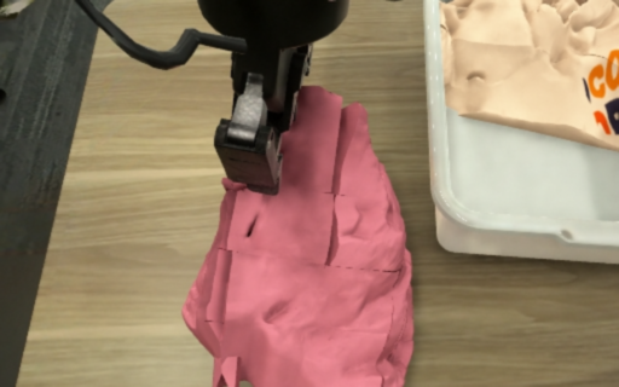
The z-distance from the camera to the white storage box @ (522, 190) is 20.2 inches.
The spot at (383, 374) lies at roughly 14.6 inches from the camera.
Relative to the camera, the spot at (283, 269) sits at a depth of 13.7 inches.
